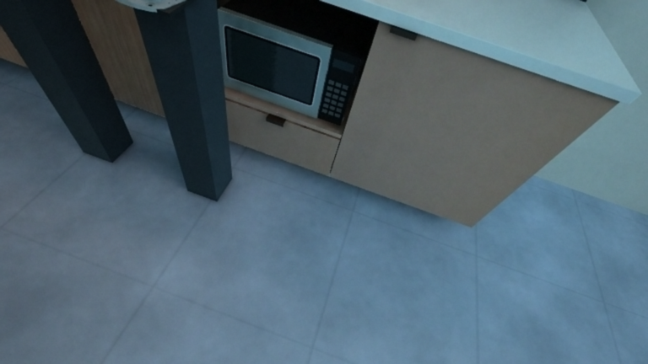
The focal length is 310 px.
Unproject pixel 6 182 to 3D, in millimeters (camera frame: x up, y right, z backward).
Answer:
(-2, -1262, -1223)

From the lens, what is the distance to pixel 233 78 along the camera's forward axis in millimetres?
1193

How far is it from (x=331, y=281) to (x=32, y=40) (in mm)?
1259

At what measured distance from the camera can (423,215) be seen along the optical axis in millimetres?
1504

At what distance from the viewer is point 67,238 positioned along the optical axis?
1.140m

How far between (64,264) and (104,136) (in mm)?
510

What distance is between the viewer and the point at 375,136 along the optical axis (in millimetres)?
1151

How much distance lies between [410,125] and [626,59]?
1021 millimetres

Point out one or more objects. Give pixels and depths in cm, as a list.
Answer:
- wooden drawer (265,137): 133.9 cm

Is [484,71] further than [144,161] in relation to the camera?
No

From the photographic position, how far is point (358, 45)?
3.377 ft

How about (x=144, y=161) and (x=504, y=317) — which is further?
(x=144, y=161)

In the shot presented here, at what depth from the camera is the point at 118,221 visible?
121.3cm

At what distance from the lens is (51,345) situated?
3.101ft

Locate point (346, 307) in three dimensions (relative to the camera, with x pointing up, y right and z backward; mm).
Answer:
(-481, 85, -1174)

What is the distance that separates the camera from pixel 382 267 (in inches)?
51.21

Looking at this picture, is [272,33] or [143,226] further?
[143,226]

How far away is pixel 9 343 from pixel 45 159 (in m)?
0.737
